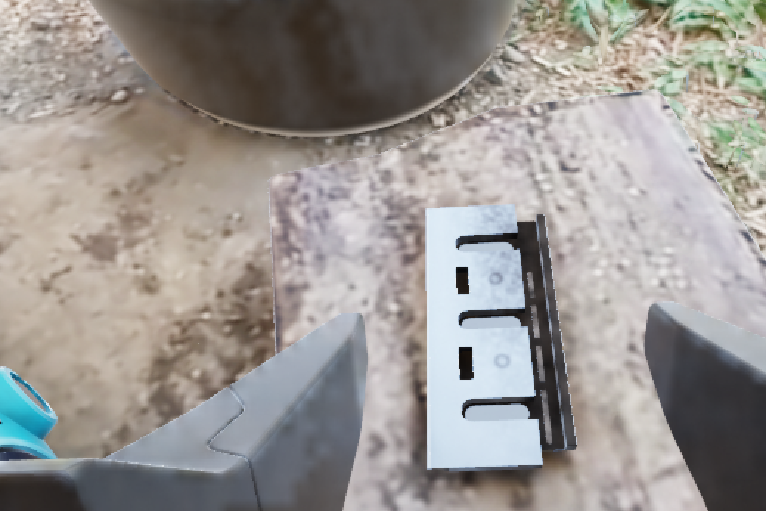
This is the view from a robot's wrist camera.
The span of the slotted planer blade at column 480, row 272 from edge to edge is 36 millimeters.
